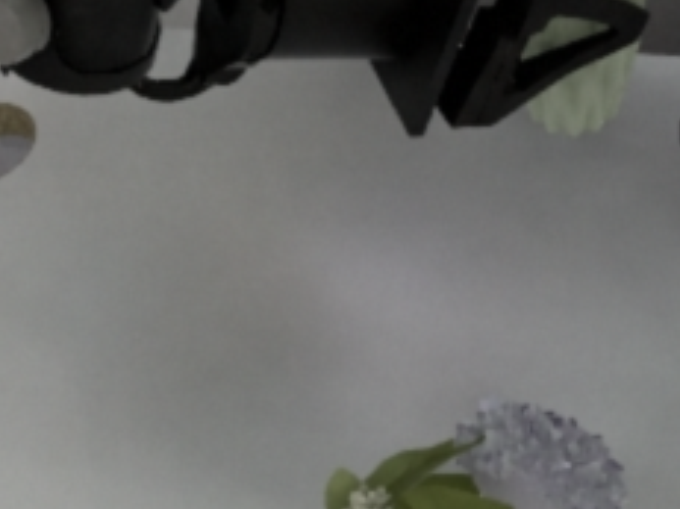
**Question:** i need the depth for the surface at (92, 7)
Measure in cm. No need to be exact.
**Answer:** 46

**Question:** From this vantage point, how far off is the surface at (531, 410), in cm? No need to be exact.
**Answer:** 48

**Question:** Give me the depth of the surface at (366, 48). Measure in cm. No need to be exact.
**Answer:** 52

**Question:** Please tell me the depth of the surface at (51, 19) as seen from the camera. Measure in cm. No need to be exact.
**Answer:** 47

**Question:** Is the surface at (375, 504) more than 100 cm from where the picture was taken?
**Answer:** No.

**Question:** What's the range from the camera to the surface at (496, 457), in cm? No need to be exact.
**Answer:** 47

